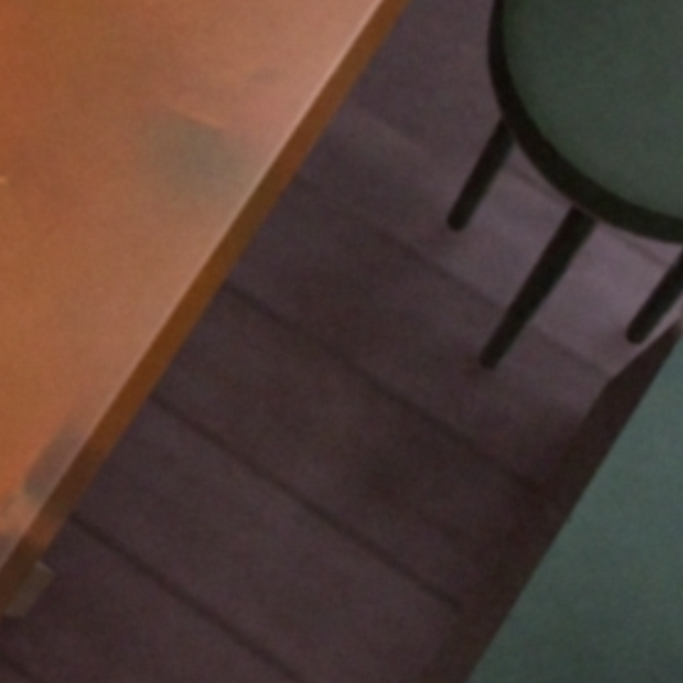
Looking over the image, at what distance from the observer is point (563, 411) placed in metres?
1.06

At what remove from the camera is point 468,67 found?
117.2cm

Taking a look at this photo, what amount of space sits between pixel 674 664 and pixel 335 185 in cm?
61.8

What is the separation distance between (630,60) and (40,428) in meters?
0.51

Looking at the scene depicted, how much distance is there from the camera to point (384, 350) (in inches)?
42.05

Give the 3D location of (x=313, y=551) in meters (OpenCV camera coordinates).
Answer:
(-0.028, 0.203, 1.003)

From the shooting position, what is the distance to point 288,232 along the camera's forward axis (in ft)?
3.62

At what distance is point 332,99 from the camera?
0.34m

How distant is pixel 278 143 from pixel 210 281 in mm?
46

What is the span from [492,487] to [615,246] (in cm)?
29.2

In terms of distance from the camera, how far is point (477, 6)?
119.6cm

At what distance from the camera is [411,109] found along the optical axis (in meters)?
1.15

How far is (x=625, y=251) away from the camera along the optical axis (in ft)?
3.65

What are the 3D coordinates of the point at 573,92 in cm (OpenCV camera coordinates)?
(14.5, -15.6, 66.8)

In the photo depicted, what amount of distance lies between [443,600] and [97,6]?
0.78m

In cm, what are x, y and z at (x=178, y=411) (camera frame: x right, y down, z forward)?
(-16.3, 7.0, 103.8)

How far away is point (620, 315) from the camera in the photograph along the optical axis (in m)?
1.09
